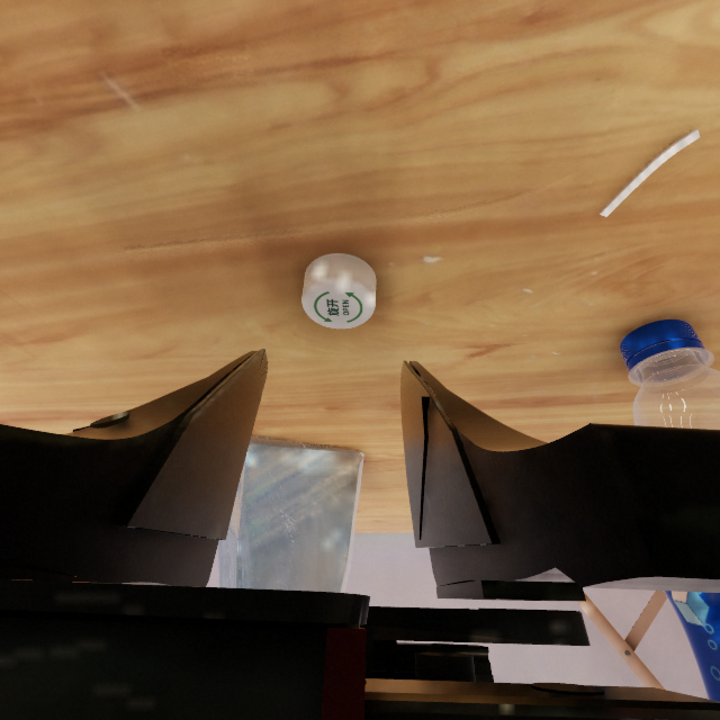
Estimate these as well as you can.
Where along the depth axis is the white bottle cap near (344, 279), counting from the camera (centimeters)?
about 14.4 cm

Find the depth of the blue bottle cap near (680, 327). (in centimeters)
about 17.3 cm

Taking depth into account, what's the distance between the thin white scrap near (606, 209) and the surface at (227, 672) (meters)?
about 0.157 m

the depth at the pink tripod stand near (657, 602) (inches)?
about 14.6 in

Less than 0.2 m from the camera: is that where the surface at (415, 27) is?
yes

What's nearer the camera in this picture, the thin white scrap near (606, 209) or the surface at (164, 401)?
the surface at (164, 401)

